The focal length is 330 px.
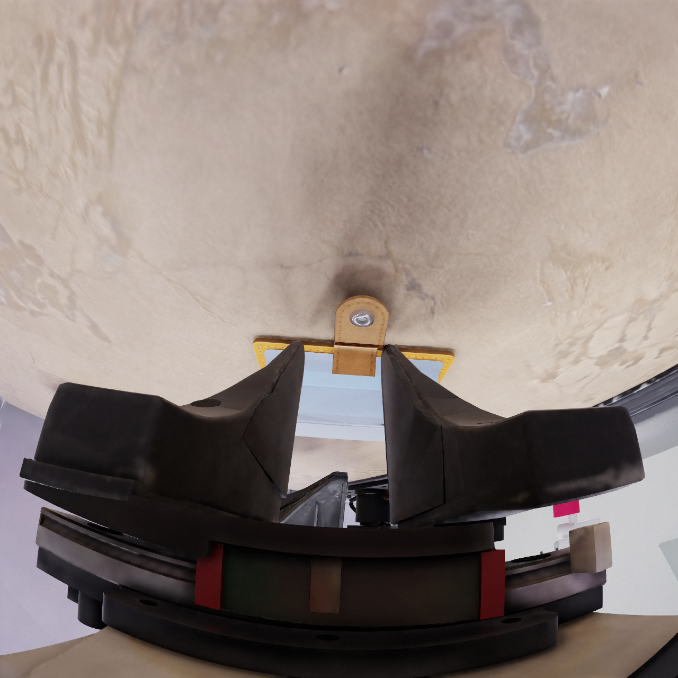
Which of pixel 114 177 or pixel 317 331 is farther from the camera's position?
pixel 317 331

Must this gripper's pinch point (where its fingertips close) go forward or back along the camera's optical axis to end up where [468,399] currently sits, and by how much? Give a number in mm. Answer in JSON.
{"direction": "forward", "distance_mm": 75}

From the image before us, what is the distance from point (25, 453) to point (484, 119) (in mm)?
878

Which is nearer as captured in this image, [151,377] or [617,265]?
[617,265]

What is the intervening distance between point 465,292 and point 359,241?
0.164ft

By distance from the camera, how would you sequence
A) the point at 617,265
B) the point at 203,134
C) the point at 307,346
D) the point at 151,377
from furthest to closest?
the point at 151,377
the point at 307,346
the point at 617,265
the point at 203,134

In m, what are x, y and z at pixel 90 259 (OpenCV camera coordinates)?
(-0.114, -0.036, 0.120)

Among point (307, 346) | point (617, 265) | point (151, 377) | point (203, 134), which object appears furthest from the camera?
point (151, 377)

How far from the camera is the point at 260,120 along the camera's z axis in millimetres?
75

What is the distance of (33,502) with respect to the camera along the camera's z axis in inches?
16.89

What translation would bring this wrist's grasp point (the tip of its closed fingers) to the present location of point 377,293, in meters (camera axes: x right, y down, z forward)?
(0.013, -0.018, -0.010)

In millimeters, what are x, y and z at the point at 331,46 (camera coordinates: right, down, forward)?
(-2, -69, 57)

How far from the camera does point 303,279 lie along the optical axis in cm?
12.9

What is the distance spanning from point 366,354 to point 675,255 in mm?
160

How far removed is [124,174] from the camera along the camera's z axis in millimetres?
86

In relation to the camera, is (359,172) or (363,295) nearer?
(359,172)

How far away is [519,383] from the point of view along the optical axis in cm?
19.5

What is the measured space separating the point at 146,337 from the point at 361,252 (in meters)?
0.138

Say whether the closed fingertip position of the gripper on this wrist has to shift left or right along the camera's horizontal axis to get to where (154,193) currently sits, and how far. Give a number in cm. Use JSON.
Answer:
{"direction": "left", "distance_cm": 6.5}

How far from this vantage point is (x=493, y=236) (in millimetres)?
103

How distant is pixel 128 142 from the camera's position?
76 millimetres

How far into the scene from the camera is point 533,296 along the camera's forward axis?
0.415 feet

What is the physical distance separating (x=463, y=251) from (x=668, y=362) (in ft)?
0.714

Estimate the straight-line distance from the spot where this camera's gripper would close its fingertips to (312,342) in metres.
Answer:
0.026

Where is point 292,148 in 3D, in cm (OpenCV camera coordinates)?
(-1.3, -5.4, 8.2)

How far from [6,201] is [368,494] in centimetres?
57.9

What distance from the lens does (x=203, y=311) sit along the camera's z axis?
15.0 cm
